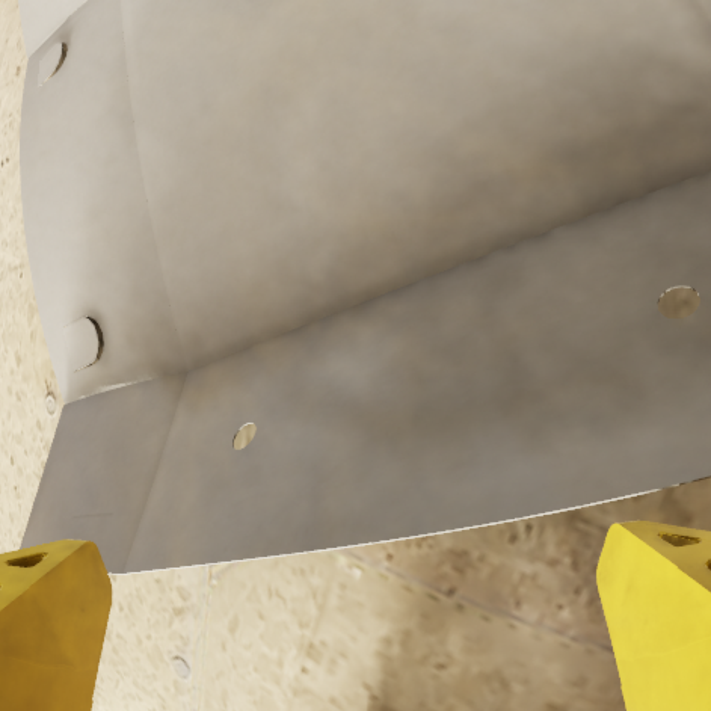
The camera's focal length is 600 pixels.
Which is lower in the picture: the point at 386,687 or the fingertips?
The point at 386,687.
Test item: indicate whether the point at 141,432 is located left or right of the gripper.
left
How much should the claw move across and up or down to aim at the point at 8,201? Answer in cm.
left 18.8 and up 2.3
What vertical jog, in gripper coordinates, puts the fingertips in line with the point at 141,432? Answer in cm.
down 3.9
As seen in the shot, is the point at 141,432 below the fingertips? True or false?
False.
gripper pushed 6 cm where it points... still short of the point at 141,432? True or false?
True.
